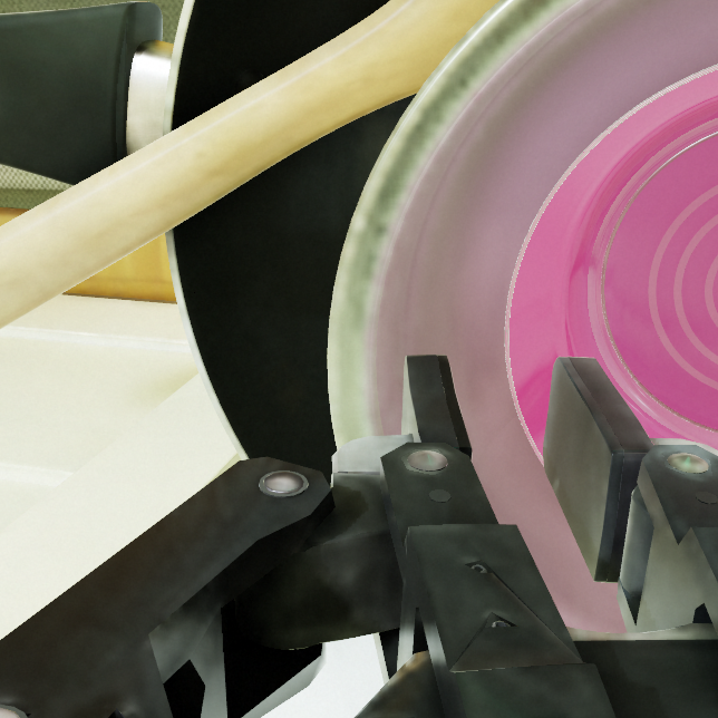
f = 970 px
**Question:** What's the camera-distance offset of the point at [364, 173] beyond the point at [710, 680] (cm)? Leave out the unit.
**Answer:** 17.7

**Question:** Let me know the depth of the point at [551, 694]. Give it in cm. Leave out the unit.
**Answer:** 7.8

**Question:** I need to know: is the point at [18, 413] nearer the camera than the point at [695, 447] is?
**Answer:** No.

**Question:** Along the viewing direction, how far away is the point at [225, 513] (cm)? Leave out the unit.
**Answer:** 11.2

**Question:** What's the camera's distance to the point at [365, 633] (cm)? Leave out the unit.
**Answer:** 12.2

